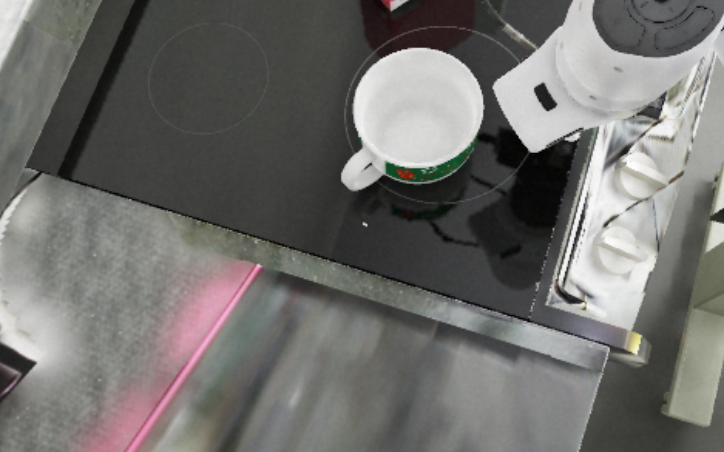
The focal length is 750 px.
If I'm looking through this camera, how far away is pixel 164,449 (cm)? Leave out the unit.
Answer:
73.1
Can you measure pixel 164,449 to pixel 209,363 (cm)? Leave out the unit.
Answer:
9.2
Give the depth of pixel 57,304 relative to the camera. Give it in cm. Leave out the unit.
Answer:
77.9
47 centimeters: is pixel 209,363 farther than that from the camera? (Y/N)
Answer:
Y
Distance, pixel 355,224 to pixel 277,28 (cm)? Leave out the unit.
Answer:
24.5
Quick sanity check: pixel 585,142 more than 180 centimeters out from the camera? (Y/N)
Answer:
N
Let me know the depth of pixel 207,344. Give it in cm. Leave out the unit.
Answer:
75.5
